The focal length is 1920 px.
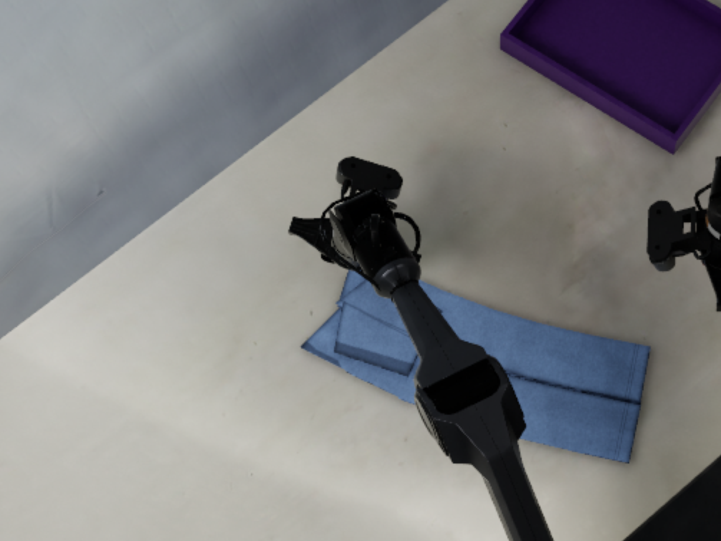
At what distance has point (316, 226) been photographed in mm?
2344

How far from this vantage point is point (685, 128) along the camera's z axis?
247.0cm

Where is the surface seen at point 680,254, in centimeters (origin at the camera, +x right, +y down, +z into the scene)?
(36.7, -1.8, 219.3)

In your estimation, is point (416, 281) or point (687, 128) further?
point (687, 128)

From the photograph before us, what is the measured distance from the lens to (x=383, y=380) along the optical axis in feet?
7.832

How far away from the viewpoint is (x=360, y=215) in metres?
2.153

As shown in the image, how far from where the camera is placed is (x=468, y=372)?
204.9 cm

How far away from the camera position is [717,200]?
81.66 inches

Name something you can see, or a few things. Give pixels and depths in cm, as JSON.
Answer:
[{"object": "box", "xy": [586, 35], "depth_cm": 257.4}]

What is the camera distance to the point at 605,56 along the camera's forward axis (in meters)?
2.559

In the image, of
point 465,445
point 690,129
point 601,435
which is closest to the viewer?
point 465,445

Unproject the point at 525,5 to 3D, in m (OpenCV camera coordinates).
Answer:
(0.221, -0.355, 2.558)

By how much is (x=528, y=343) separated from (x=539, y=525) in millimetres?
401

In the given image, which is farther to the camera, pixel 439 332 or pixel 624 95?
pixel 624 95

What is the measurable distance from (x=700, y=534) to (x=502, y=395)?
1.144 meters

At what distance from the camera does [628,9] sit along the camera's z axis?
2587 millimetres

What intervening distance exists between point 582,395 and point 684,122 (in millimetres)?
391

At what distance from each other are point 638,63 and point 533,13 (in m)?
0.159
